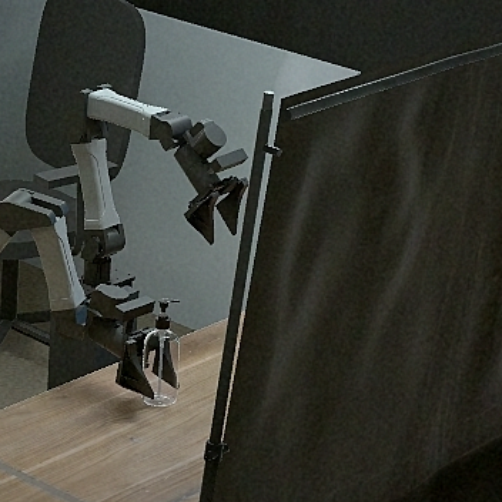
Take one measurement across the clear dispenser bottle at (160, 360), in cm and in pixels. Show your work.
Real span ~ 15.5 cm
Opposite edges: (158, 406), (162, 329)
Span in pixels = sqrt((162 - 158)**2 + (406 - 329)**2) = 77 px
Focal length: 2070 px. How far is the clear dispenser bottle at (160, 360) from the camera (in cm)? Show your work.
Depth = focal length * real span / span in pixels = 2070 * 15.5 / 77 = 416.7 cm
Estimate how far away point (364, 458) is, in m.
3.693
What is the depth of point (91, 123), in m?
4.545
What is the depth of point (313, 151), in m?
3.156
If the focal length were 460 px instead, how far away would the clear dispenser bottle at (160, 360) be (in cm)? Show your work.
Depth = focal length * real span / span in pixels = 460 * 15.5 / 77 = 92.6 cm
